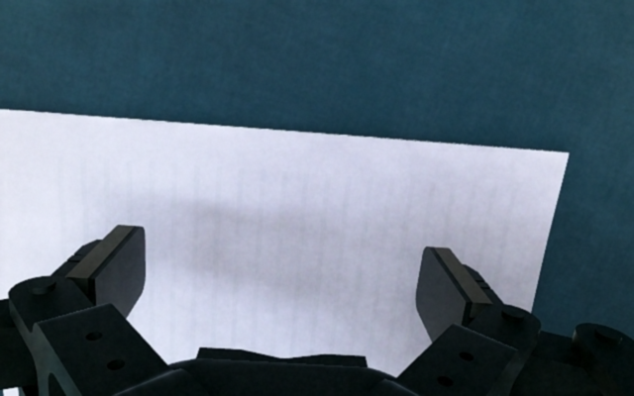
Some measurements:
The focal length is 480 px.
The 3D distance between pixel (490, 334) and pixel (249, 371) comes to 50 millimetres.
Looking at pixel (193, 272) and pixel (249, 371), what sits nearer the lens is pixel (249, 371).
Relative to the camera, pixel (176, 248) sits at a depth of 181 millimetres.
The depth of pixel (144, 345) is 76 millimetres.
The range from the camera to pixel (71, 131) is 167 millimetres.
